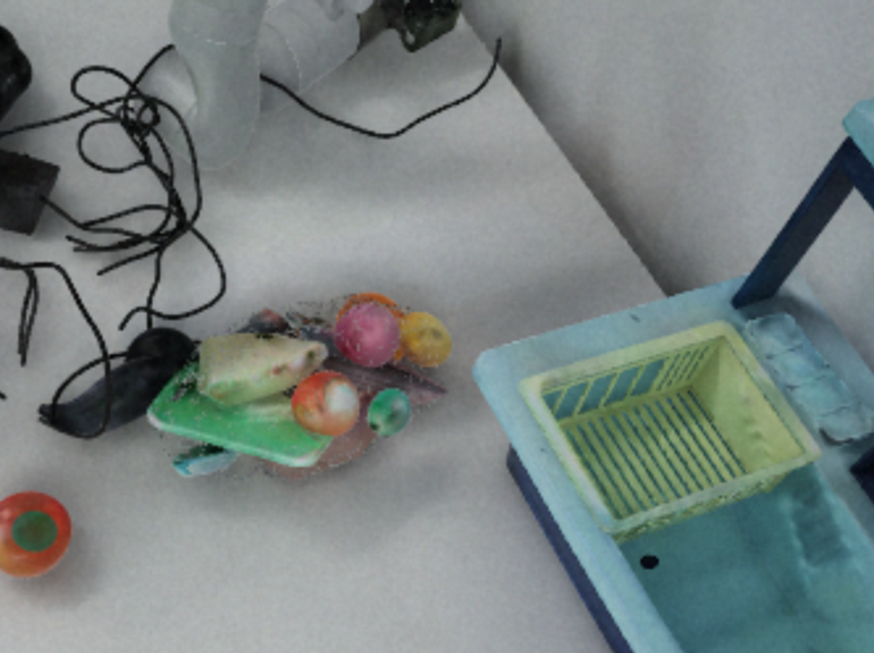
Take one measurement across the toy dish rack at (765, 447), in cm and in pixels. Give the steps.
True size: about 13.1 cm
Opposite edges: (642, 343), (703, 513)
Size in the image = sqrt((703 - 642)^2 + (513 - 343)^2) = 181 px
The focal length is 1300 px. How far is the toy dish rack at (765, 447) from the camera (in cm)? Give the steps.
Depth = focal length * true size / size in the image = 1300 * 13.1 / 181 = 94.1 cm
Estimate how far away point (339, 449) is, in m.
0.960
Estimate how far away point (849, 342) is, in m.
0.977
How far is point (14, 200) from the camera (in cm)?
100.5
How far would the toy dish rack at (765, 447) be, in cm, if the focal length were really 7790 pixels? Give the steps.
Depth = focal length * true size / size in the image = 7790 * 13.1 / 181 = 563.8 cm
